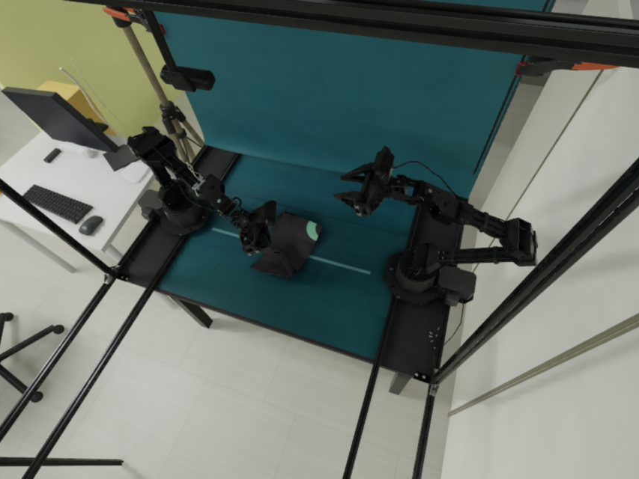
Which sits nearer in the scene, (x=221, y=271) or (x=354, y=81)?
(x=354, y=81)

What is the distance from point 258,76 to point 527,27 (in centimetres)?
119.1

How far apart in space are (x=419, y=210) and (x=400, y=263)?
1.013ft

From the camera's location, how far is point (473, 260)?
101.1cm

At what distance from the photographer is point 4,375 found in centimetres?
181.5

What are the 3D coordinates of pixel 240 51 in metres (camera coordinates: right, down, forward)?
(-0.270, -0.643, 1.214)

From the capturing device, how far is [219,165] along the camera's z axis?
1.62 meters

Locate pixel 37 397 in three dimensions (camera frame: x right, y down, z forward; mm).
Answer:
(-1421, 795, 1800)

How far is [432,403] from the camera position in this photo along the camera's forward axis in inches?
39.90

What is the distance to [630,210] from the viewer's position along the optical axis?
0.32 meters

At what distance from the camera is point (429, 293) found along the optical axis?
1.18 metres

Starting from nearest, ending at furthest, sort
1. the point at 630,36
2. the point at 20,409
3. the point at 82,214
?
the point at 630,36 < the point at 20,409 < the point at 82,214

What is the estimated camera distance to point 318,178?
5.017 feet

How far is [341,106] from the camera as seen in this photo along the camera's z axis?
1.27 meters

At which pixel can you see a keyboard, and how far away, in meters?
[59, 201], 1.573 meters

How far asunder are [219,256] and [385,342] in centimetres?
68.5

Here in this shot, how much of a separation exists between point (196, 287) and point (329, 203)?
607mm

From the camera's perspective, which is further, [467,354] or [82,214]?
[82,214]
